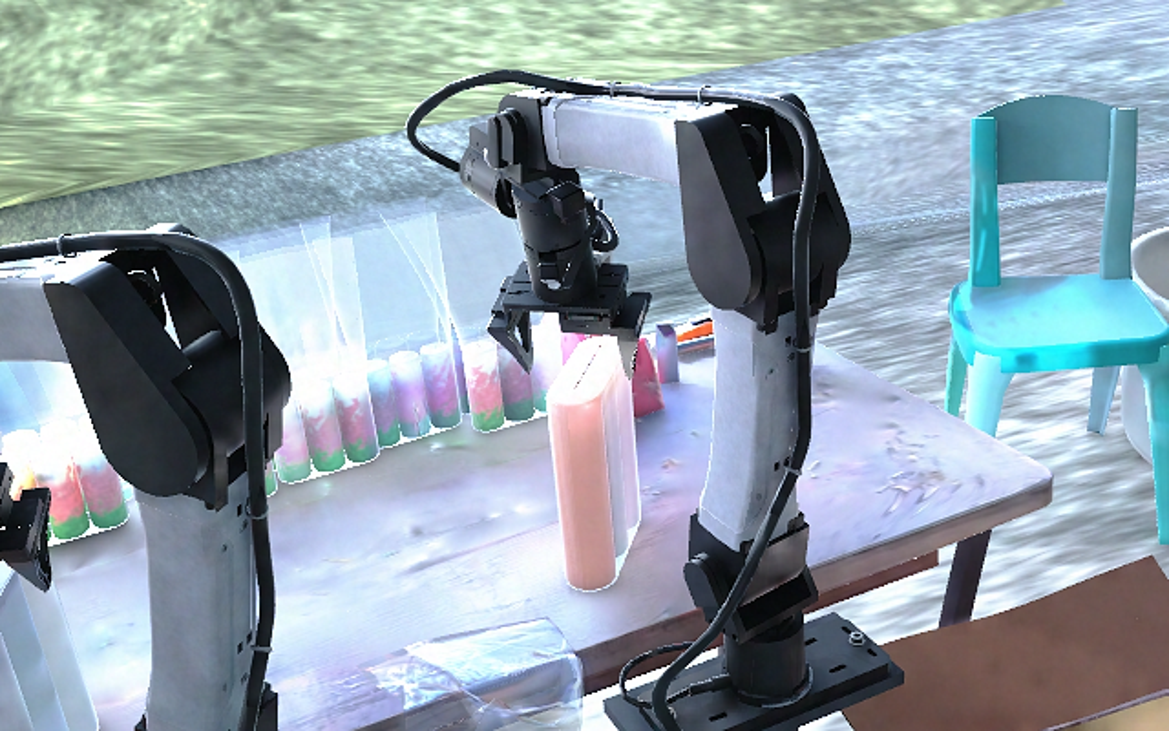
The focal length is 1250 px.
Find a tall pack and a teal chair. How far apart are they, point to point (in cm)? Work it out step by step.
Tall pack: pixel (600, 540), depth ~ 113.7 cm
Teal chair: pixel (1091, 145), depth ~ 252.6 cm
Offset across the image ~ 117.6 cm
Depth offset = 252.6 - 113.7 = 138.9 cm
Straight-line distance = sqrt(offset across the image**2 + depth offset**2) = sqrt(117.6**2 + 138.9**2) = 182.0 cm
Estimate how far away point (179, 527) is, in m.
0.691
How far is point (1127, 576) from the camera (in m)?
1.344
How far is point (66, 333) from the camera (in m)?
0.634
